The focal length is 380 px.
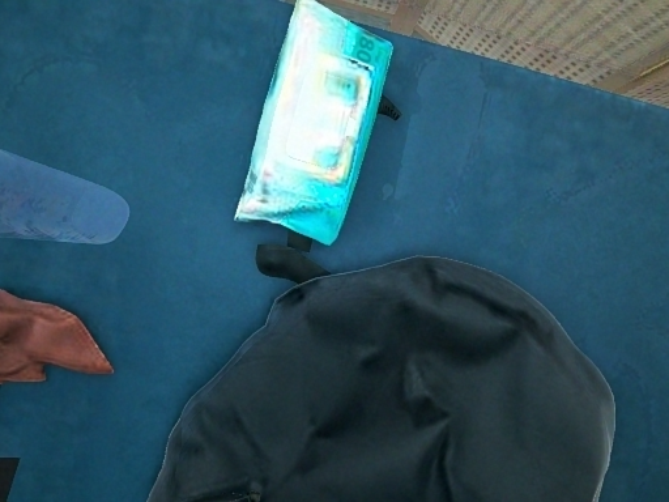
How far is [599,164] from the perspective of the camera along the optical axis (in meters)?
0.39

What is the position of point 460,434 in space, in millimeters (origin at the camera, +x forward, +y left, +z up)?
(292, -98, -143)

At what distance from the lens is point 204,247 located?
1.144 feet

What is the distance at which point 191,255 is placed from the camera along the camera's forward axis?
347mm

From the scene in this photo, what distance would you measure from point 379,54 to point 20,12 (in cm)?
32.4

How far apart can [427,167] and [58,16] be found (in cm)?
36.7

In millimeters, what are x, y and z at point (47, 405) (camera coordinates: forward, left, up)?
(333, 255, -138)

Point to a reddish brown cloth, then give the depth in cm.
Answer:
(43, 334), 32.4 cm

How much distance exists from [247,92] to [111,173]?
14.5 cm

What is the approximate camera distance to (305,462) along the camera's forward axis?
27.9 cm

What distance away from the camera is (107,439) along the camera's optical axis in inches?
13.30

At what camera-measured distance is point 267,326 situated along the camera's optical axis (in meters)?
0.33

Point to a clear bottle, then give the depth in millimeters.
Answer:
(85,204), 268 millimeters

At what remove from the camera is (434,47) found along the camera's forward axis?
1.226ft

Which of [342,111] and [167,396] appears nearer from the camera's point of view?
[342,111]

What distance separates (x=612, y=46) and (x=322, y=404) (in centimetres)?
90.1

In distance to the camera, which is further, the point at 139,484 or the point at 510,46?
the point at 510,46

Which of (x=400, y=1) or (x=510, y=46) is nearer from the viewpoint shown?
(x=510, y=46)

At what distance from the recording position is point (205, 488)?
0.904ft
